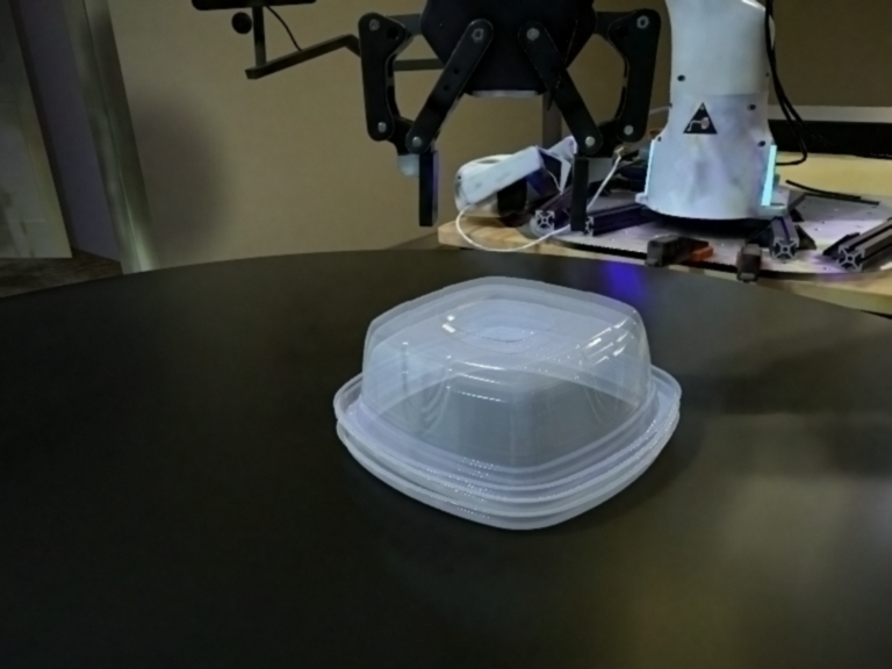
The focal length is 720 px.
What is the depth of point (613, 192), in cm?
114.9
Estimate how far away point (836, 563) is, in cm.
31.1
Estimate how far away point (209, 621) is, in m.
0.296
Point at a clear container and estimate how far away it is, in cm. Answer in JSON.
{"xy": [438, 373], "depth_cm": 35.4}
